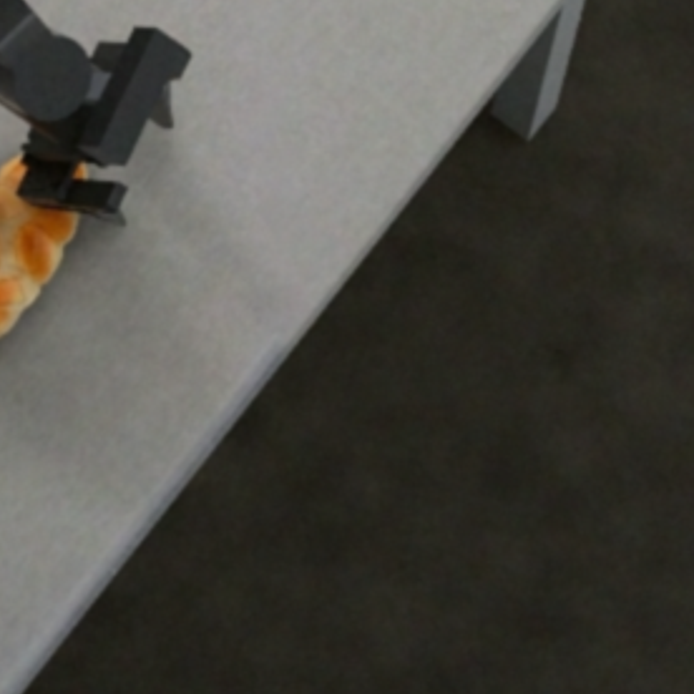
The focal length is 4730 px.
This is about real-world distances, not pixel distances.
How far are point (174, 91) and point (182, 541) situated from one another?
0.808 meters

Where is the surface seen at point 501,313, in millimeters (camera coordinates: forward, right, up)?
(4073, 133, 29)

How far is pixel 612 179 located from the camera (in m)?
4.106

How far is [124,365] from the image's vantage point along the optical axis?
323.5 cm

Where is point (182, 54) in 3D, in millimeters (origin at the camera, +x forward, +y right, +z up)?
(3151, -110, 195)

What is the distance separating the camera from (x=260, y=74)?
3288 mm

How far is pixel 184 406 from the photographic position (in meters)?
3.230

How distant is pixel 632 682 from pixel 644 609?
0.063 m

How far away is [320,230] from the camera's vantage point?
3.263 meters

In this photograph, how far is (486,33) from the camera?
3301 millimetres

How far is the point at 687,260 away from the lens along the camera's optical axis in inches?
161.05

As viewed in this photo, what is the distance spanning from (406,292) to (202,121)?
2.683ft

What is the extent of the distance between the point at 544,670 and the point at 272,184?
853 mm

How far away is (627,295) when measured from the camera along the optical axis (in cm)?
408.1

